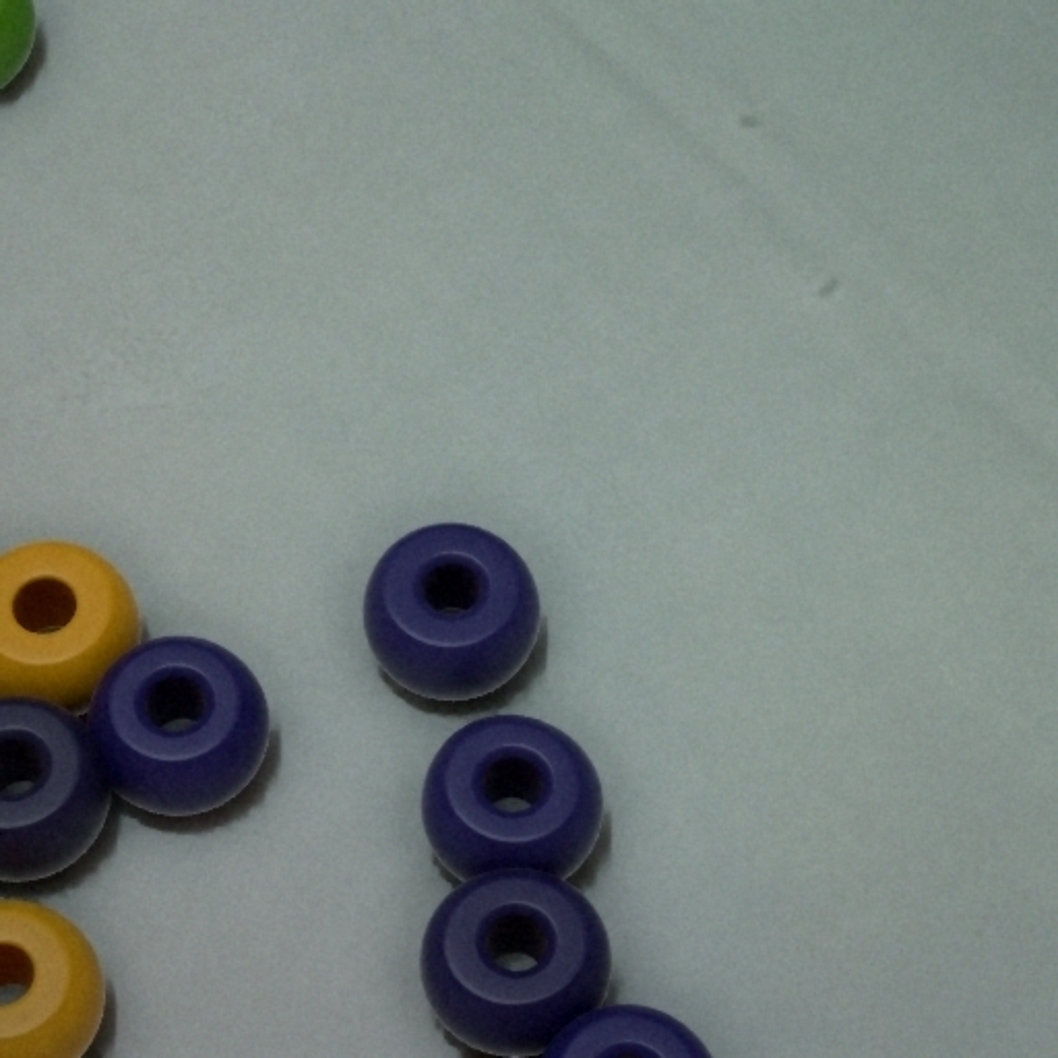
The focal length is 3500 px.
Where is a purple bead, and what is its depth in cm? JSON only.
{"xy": [548, 771], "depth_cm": 57.8}
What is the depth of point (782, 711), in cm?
60.5
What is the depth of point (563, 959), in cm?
56.2
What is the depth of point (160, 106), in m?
0.665
